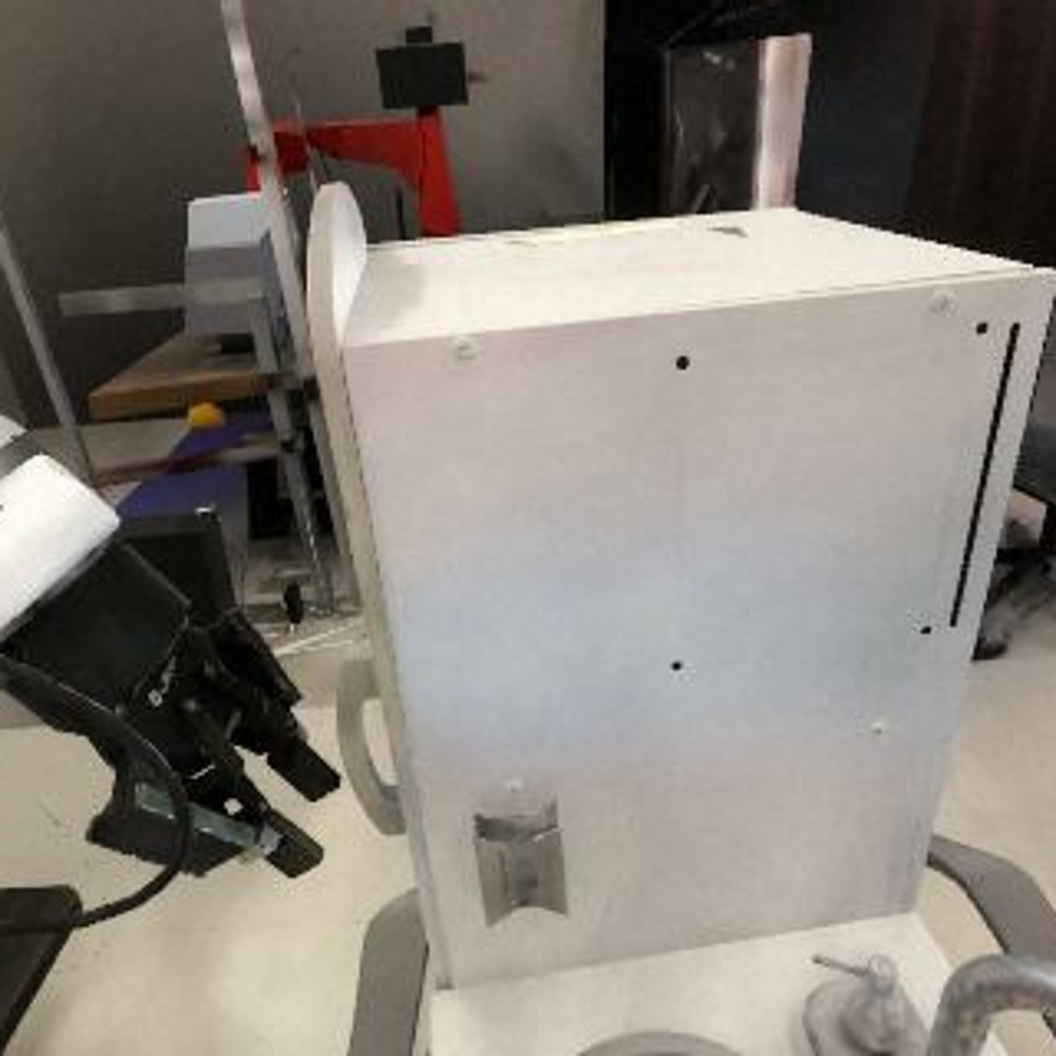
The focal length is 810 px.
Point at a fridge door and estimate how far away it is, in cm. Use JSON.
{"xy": [364, 678], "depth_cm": 40.4}
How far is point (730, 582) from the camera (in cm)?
37.4
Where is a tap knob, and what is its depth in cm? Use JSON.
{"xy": [866, 1004], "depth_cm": 40.5}
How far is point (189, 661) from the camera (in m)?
0.380
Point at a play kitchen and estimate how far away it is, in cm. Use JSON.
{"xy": [645, 466], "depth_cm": 34.1}
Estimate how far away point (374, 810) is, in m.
0.445
